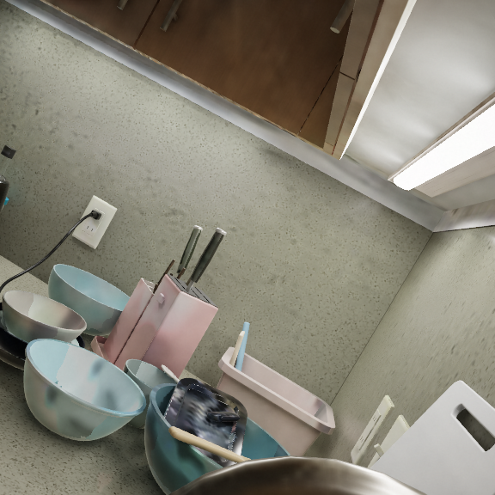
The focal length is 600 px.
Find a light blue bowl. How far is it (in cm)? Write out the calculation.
Location: (65, 394)
Endpoints: (24, 367), (130, 420)
Span in pixels = √((130 - 24)² + (420 - 367)²) = 119 px
Actual span ≈ 17.0 cm
Depth = focal length × actual span / span in pixels = 600 × 17.0 / 119 = 85.7 cm
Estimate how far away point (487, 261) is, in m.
0.879
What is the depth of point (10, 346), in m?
0.967
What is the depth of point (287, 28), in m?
1.140
